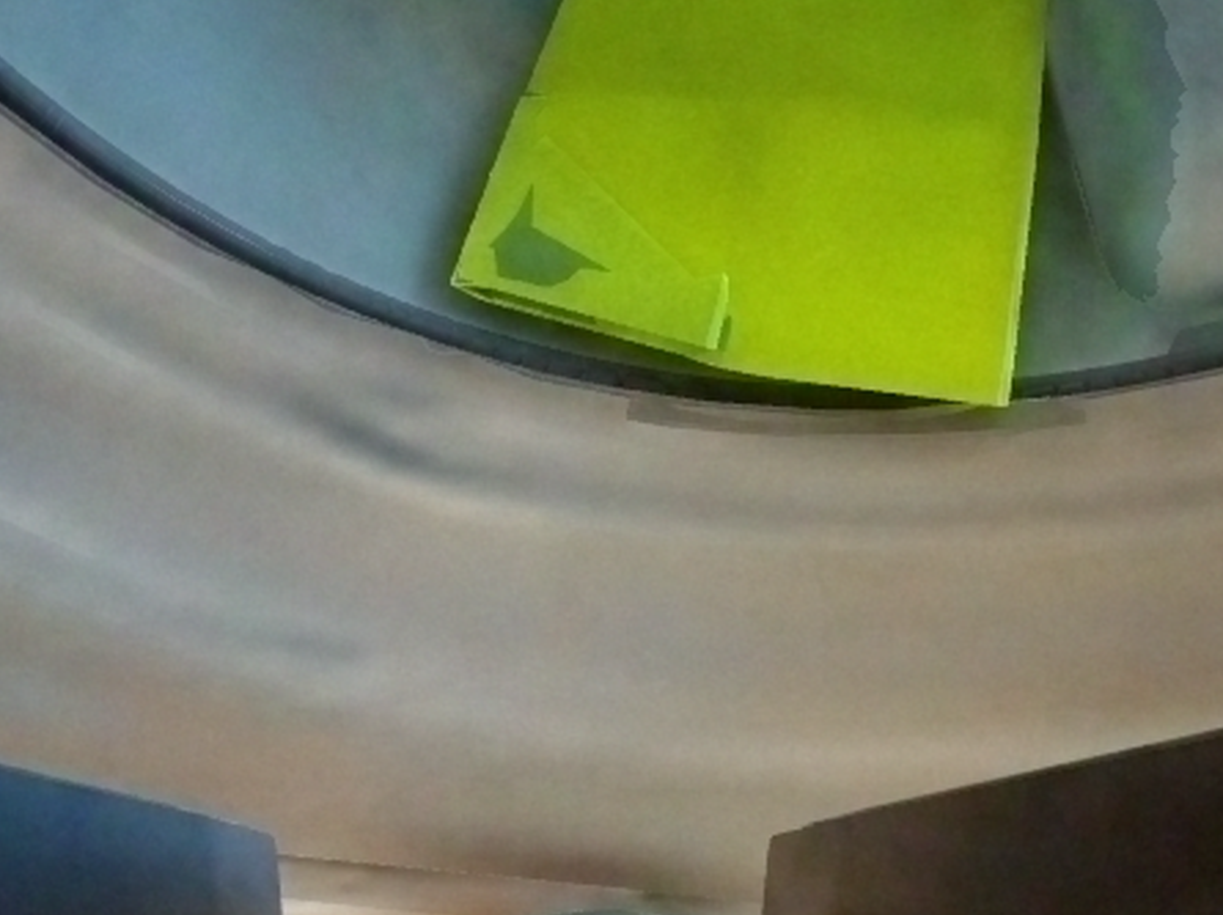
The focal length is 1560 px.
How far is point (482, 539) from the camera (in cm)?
19.7
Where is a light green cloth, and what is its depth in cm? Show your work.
Location: (798, 234)
Edges: (511, 118), (1033, 183)
Span in pixels = sqrt((1033 - 511)**2 + (183 - 118)**2) = 526 px
Real span ~ 6.6 cm
Depth = focal length * real span / span in pixels = 1560 * 6.6 / 526 = 19.6 cm
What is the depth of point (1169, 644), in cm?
18.5
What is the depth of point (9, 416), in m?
0.18
